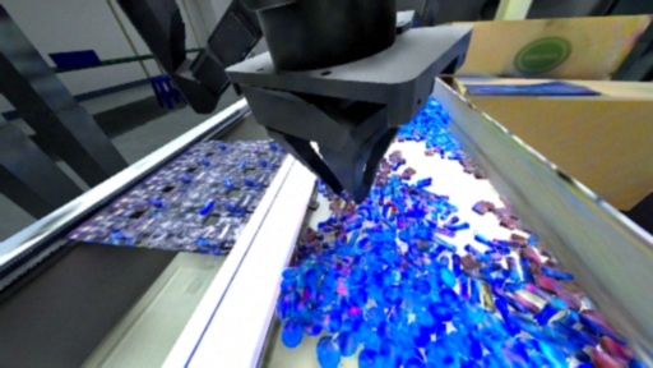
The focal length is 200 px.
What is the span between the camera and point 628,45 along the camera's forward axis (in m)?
0.327

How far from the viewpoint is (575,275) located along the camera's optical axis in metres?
0.123

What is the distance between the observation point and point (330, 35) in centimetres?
6.8

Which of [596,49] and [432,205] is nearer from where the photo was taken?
[432,205]

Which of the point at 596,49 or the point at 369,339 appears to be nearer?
the point at 369,339

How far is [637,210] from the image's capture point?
2.153ft

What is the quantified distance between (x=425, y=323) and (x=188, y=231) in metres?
0.206

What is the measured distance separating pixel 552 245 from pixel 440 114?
24.9cm

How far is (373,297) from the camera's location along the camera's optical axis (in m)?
0.121

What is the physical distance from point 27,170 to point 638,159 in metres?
0.886

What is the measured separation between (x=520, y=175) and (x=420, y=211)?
0.085 meters

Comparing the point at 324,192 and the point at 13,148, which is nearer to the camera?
the point at 324,192

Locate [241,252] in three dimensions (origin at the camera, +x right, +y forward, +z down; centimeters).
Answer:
(-6.7, 16.0, 5.4)

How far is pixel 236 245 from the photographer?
165 millimetres

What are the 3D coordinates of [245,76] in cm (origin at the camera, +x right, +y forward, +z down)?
(-3.9, 9.7, -5.1)

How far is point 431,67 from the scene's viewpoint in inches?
2.38

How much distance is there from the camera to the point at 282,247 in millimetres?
161
